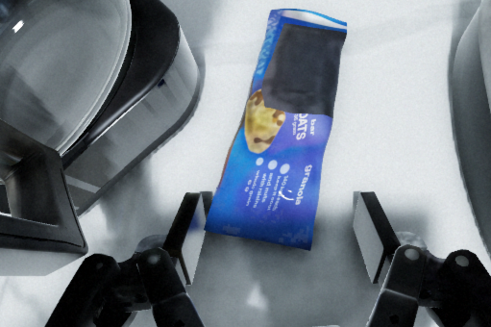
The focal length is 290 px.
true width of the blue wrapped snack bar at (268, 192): 0.05 m
